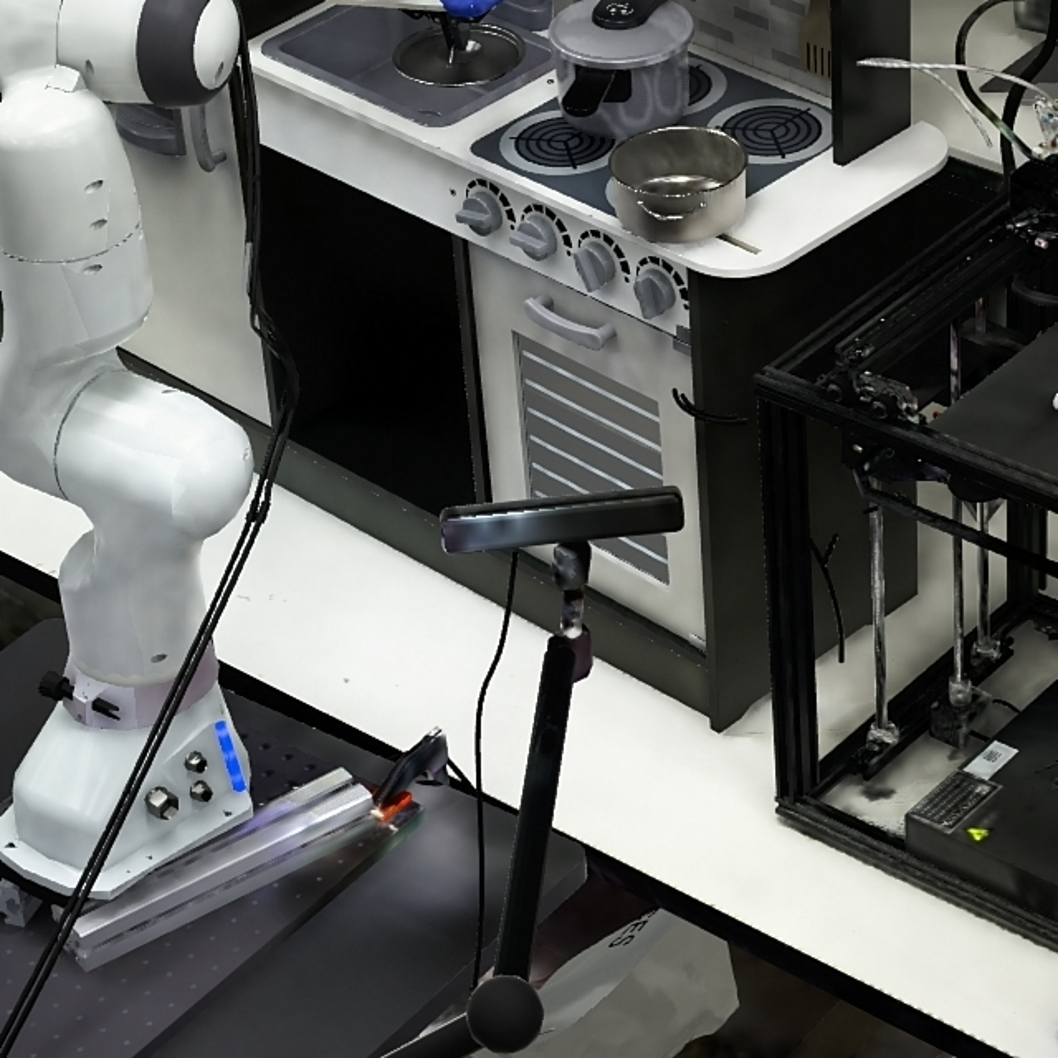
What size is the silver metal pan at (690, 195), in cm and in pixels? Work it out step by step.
True size ~ 11.3 cm
Opposite edges: (613, 185), (745, 185)
Size in pixels = 745 - 613 = 132 px
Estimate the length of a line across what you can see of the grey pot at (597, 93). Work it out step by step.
True size ~ 11.7 cm
Opposite edges: (559, 96), (689, 91)
Size in pixels = sqrt((689 - 559)**2 + (96 - 91)**2) = 130 px
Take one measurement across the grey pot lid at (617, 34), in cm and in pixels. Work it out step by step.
True size ~ 13.0 cm
Opposite edges: (548, 34), (693, 34)
Size in pixels = 693 - 548 = 145 px
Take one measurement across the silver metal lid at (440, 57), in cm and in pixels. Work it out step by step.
True size ~ 12.0 cm
Opposite edges: (392, 61), (527, 50)
Size in pixels = sqrt((527 - 392)**2 + (61 - 50)**2) = 135 px
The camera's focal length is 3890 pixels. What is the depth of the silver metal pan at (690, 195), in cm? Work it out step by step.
Depth = focal length * true size / size in pixels = 3890 * 11.3 / 132 = 333.0 cm
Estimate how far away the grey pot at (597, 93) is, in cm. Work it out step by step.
Depth = focal length * true size / size in pixels = 3890 * 11.7 / 130 = 350.1 cm
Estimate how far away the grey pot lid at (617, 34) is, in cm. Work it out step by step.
Depth = focal length * true size / size in pixels = 3890 * 13.0 / 145 = 348.8 cm
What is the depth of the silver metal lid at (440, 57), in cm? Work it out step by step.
Depth = focal length * true size / size in pixels = 3890 * 12.0 / 135 = 345.8 cm
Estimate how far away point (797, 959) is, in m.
3.373
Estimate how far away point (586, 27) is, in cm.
346.3
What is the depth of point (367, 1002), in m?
3.029
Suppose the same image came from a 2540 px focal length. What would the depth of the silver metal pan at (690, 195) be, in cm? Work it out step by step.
Depth = focal length * true size / size in pixels = 2540 * 11.3 / 132 = 217.4 cm
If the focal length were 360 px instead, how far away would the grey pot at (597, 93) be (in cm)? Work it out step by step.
Depth = focal length * true size / size in pixels = 360 * 11.7 / 130 = 32.4 cm
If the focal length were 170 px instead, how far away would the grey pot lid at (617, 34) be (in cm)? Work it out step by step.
Depth = focal length * true size / size in pixels = 170 * 13.0 / 145 = 15.2 cm
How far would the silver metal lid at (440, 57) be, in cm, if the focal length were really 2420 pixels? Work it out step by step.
Depth = focal length * true size / size in pixels = 2420 * 12.0 / 135 = 215.1 cm
